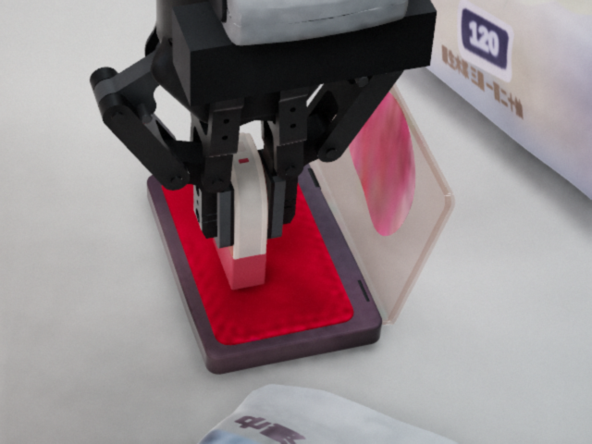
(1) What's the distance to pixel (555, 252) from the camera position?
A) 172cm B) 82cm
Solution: B
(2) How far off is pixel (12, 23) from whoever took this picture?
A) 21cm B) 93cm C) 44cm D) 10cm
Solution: B
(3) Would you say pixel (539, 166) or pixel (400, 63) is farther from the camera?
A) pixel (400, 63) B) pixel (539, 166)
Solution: B
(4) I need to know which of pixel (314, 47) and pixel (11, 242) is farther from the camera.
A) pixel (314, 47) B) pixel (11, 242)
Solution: B
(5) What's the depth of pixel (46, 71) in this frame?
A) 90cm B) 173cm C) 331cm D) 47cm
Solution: A
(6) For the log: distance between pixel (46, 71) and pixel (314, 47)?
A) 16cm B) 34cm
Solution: B
